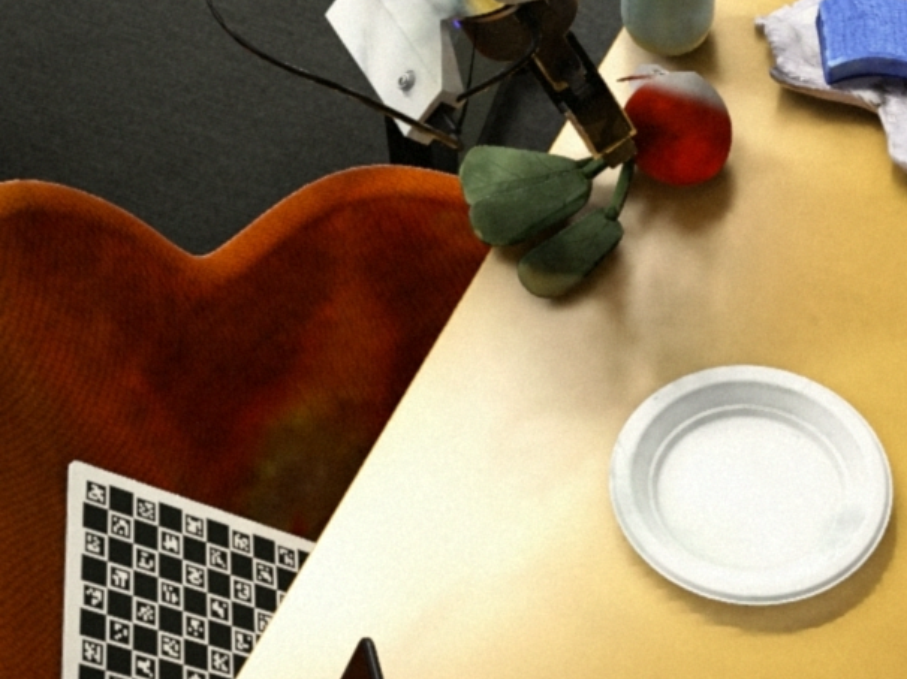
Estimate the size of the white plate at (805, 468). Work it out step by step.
Real size ≈ 17.1 cm
Edge pixels: (609, 485), (891, 485)
Size in the image = 891 − 609 = 282 px
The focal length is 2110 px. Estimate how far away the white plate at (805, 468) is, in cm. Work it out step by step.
Depth = focal length × real size / size in the image = 2110 × 17.1 / 282 = 127.9 cm
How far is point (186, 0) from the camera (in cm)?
263.5
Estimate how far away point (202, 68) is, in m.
2.561
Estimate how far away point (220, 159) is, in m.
2.468
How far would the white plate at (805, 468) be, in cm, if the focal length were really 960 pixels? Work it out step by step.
Depth = focal length × real size / size in the image = 960 × 17.1 / 282 = 58.2 cm
